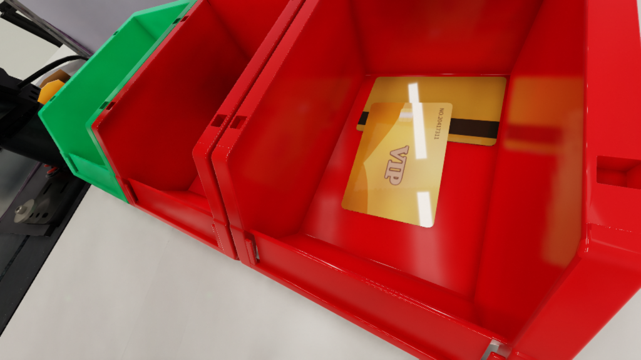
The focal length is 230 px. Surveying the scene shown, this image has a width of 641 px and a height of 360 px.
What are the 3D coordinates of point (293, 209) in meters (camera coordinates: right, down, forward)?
(-0.017, 0.018, 0.137)

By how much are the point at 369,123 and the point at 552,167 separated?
0.372 feet

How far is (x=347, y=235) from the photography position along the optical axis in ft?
0.447

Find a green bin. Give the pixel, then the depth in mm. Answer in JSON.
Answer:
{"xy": [87, 102], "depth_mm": 223}

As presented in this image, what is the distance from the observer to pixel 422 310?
7.2 centimetres

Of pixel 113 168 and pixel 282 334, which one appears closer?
pixel 282 334

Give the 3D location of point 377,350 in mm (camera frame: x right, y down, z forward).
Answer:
(28, 83, 110)

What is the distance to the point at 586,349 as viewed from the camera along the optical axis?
0.288 ft

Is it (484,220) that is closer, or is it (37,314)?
(484,220)

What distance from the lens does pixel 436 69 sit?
0.163 meters

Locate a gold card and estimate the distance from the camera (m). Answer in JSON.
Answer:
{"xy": [476, 125], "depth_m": 0.138}

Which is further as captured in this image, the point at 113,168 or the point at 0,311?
the point at 0,311

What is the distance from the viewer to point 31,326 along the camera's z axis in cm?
20.0

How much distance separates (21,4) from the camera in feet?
1.414

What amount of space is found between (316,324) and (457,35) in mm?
190

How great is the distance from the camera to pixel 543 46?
0.093 m

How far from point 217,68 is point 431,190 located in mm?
204

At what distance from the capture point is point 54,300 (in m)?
0.205

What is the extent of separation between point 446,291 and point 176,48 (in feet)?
0.783
